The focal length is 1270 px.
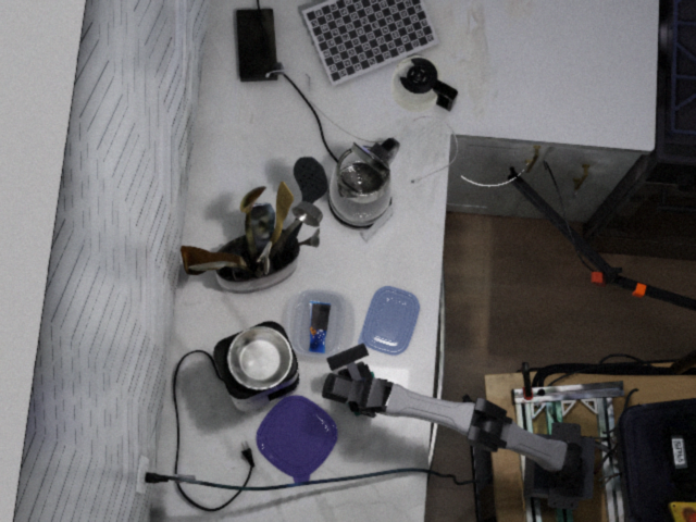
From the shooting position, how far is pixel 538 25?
10.647 feet

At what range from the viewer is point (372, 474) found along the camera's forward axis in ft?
9.63

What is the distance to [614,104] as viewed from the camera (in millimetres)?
3202

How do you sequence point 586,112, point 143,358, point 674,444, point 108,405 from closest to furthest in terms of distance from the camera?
1. point 108,405
2. point 143,358
3. point 674,444
4. point 586,112

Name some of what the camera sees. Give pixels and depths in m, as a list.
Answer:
- black socket block (260,60): 3.168 m
- round metal bowl (256,347): 2.787 m
- purple plastic lid (306,424): 2.997 m
- chequered board (358,32): 3.185 m
- glass kettle (360,181): 3.060 m
- round spoon (245,203): 2.812 m

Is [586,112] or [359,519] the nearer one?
[359,519]

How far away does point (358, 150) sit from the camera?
9.315 ft

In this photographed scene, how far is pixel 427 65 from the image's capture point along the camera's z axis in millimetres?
3112

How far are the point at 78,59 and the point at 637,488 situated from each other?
1.79 m

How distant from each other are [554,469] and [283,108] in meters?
1.10

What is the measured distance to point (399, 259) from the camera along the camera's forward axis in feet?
10.16

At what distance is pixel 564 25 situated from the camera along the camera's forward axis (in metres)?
3.25

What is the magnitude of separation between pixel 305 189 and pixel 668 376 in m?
1.07

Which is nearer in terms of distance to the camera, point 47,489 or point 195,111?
point 47,489

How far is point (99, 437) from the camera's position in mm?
2195

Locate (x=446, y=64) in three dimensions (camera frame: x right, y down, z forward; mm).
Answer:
(248, -495, 3215)

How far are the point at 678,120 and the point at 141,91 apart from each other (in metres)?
1.49

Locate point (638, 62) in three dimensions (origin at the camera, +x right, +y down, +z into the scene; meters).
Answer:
(0.737, -0.503, 3.229)
